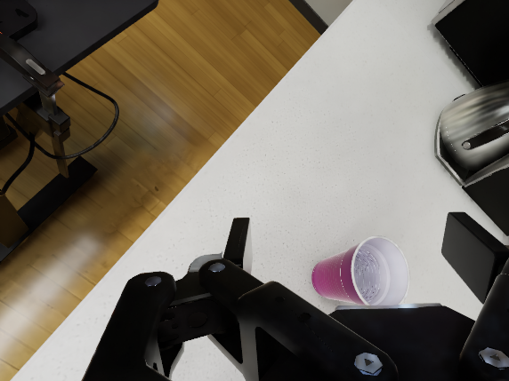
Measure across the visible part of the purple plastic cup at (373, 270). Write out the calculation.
Real span ≈ 13.2 cm
Endpoints: (312, 270), (409, 270)
Span in pixels = 409 - 312 = 97 px
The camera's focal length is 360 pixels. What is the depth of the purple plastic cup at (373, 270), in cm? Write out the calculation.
Distance from the camera = focal length × real span / span in pixels = 360 × 13.2 / 97 = 49.0 cm
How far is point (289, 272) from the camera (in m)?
0.511
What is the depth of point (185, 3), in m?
1.531
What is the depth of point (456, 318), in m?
0.094
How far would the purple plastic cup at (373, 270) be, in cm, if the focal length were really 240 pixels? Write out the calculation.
Distance from the camera = focal length × real span / span in pixels = 240 × 13.2 / 97 = 32.7 cm
